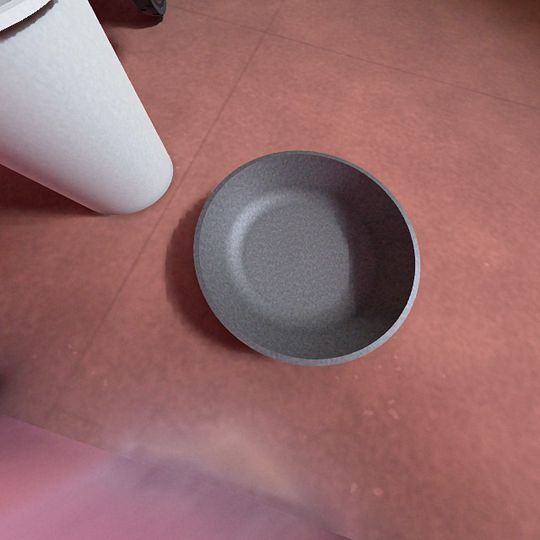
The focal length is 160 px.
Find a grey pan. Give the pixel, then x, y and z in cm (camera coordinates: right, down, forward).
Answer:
(306,269), at (6.3, -0.1, 26.7)

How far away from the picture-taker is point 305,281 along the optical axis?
26.2cm

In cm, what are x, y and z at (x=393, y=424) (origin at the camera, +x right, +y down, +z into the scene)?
(17.6, 22.1, 22.3)

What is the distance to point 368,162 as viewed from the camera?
0.33 m

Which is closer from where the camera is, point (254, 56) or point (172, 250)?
point (172, 250)

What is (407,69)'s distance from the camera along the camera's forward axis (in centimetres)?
41.5

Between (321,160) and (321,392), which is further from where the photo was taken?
(321,160)

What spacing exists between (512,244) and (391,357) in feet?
1.12

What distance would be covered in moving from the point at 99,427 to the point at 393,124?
767 mm

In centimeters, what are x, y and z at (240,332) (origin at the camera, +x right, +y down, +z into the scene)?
(-3.5, 7.4, 18.3)

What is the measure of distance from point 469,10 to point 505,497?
1219mm

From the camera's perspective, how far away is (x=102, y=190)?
0.22m

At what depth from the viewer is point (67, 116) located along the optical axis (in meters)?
0.15

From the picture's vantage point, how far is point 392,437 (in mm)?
219

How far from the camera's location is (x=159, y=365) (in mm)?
226

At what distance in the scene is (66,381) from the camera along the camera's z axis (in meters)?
0.22

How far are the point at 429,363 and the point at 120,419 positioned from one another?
455mm

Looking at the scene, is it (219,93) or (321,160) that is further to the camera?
(219,93)
